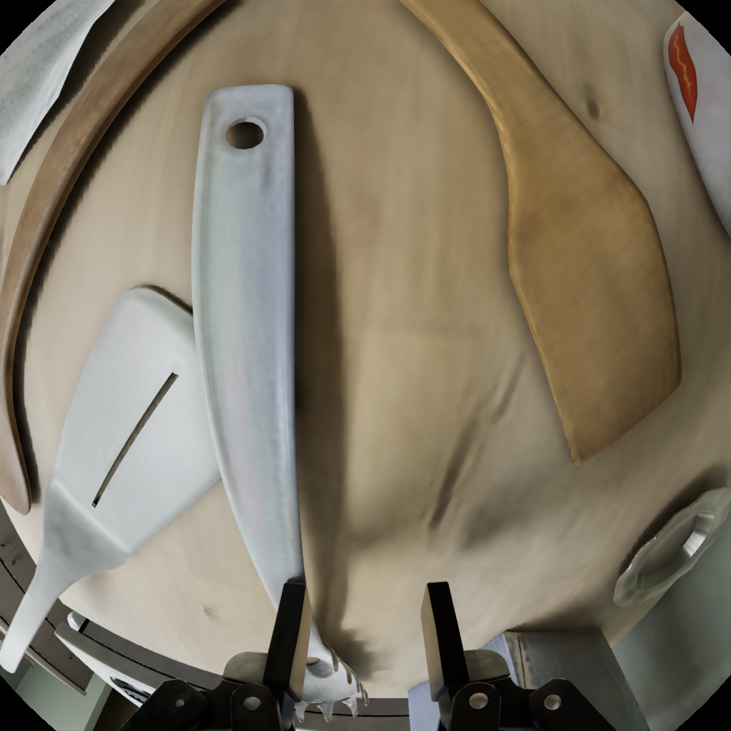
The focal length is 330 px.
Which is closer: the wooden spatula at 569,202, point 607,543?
wooden spatula at 569,202
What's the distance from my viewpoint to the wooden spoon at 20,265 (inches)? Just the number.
2.7
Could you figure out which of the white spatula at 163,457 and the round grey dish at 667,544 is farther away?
round grey dish
